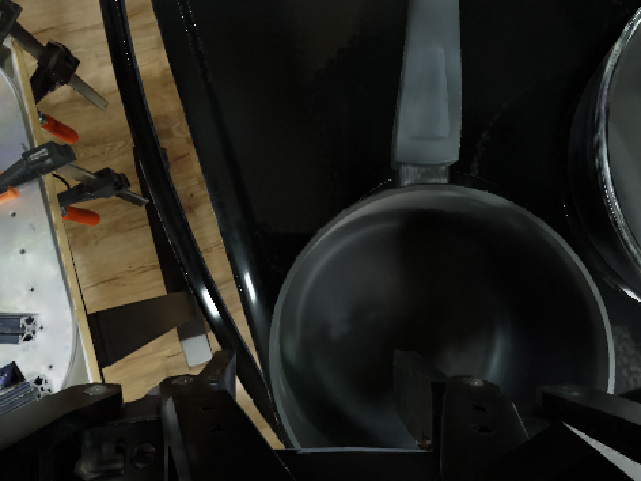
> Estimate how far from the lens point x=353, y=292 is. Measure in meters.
about 0.293 m
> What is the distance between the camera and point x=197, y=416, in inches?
about 2.4 in
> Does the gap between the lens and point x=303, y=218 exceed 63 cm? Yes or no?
no
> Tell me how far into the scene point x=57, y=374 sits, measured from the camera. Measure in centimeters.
about 36.2 cm
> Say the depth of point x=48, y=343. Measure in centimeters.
about 36.3 cm
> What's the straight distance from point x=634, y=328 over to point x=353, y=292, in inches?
about 8.9 in
